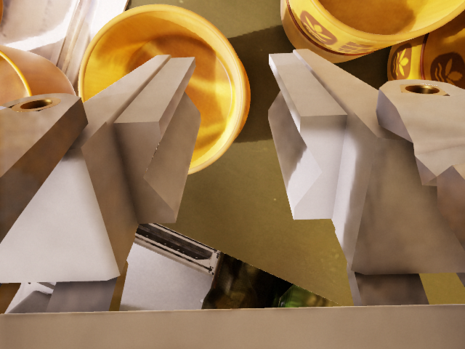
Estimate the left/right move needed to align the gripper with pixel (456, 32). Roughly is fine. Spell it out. Right: four inches.
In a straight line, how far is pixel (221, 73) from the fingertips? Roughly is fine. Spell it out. Four inches.
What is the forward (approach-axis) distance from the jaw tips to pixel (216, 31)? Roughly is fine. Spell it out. Two inches.
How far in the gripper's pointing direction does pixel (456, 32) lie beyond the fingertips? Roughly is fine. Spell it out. Three inches.
